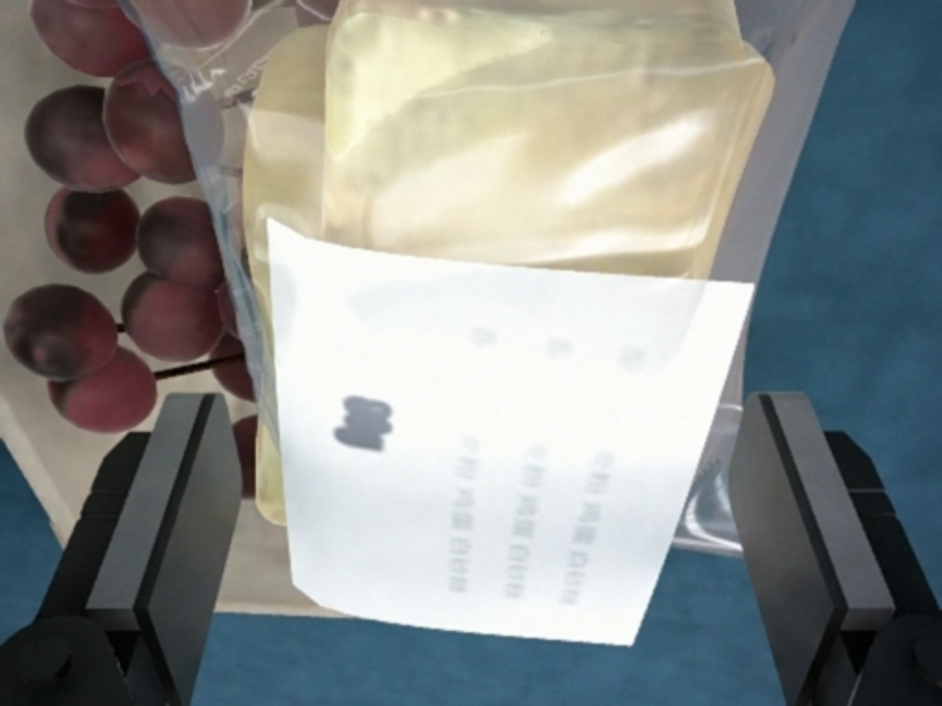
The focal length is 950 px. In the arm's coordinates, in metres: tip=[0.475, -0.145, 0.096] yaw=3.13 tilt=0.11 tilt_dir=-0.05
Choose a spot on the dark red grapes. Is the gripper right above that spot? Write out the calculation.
Dark red grapes: pixel (111, 124)
Where the gripper would land: (495, 357)
Offset right in the image ~ -0.057 m
Offset up in the image ~ 0.033 m
Image right, in the arm's axes = (cos(yaw), sin(yaw)) = (cos(3.13), sin(3.13)) = (-1.000, 0.012)
Image up, in the arm's axes = (-sin(yaw), cos(yaw)) = (-0.012, -1.000)
Move = offset right * image right + offset up * image up = -0.057 * (-1.000, 0.012) + 0.033 * (-0.012, -1.000) = (0.057, -0.034) m
New position = tip + move = (0.475, -0.145) + (0.057, -0.034) = (0.532, -0.179) m
Distance to move = sqrt(0.057**2 + (-0.034)**2) = 0.066 m
Lined up (within 0.02 m)? 0.066 >= 0.02, so no
